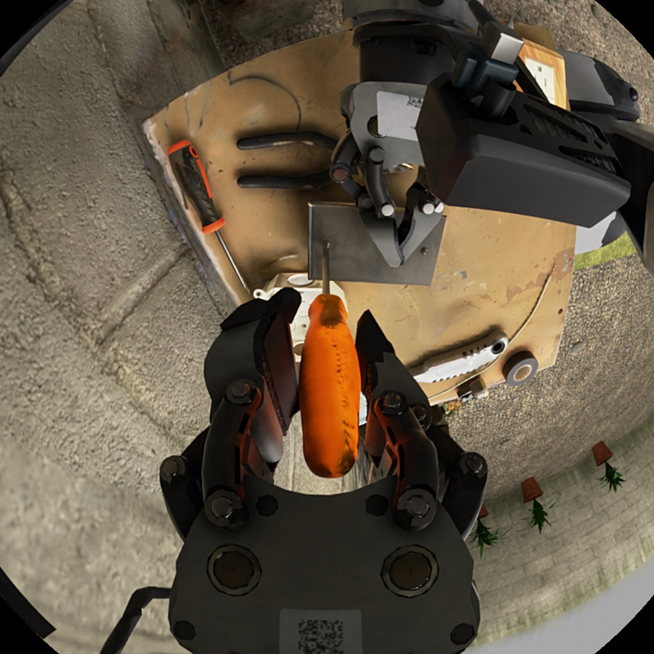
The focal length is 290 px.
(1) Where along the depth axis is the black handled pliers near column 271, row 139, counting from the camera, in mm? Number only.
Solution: 200
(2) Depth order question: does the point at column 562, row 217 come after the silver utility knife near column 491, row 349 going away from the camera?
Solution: No.
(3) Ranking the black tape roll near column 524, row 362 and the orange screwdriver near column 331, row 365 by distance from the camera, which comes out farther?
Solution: black tape roll
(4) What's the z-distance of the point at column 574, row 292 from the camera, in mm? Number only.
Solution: 1164
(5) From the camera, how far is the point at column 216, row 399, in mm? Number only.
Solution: 91
